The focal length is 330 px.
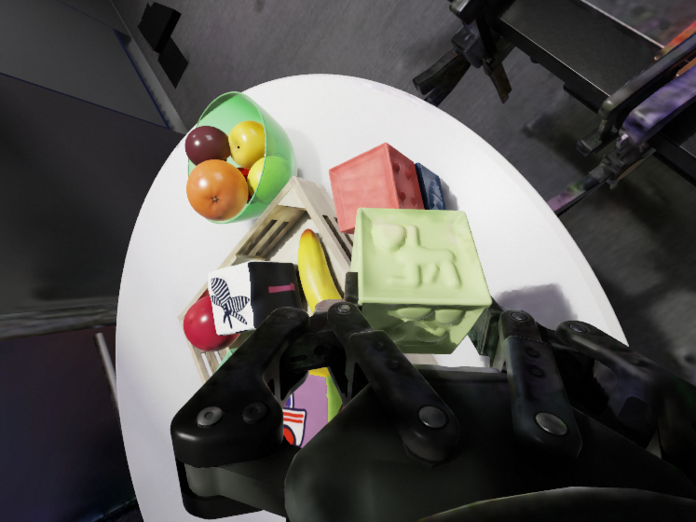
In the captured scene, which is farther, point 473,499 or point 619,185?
point 619,185

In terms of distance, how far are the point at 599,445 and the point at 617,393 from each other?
0.124 ft

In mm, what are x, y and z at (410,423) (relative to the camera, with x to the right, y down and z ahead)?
(13, 34, 69)

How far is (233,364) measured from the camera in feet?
0.292

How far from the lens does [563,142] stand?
115.1 cm

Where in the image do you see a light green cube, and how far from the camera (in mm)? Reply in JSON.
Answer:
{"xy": [431, 260], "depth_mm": 143}

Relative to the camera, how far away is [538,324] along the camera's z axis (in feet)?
0.417

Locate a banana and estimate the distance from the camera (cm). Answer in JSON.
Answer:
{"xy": [311, 267], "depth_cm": 36.7}

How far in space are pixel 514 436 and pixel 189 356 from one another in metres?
0.600

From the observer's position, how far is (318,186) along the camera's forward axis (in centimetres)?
38.7

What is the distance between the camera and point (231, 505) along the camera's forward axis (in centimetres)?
7.5

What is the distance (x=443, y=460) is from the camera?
0.067 m

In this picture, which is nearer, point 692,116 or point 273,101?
point 692,116

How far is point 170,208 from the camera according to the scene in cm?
60.7

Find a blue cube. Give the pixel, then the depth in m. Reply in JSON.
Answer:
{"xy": [429, 188], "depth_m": 0.292}

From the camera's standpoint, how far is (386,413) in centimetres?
7.9

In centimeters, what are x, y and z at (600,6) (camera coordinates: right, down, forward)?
(23.0, -23.2, 29.9)

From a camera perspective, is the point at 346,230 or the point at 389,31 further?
the point at 389,31

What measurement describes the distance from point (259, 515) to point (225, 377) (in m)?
0.514

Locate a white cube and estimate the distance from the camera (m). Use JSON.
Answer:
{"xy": [245, 296], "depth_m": 0.356}

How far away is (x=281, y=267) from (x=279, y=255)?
0.162ft

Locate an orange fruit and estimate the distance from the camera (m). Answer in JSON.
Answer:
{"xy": [208, 186], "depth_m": 0.357}
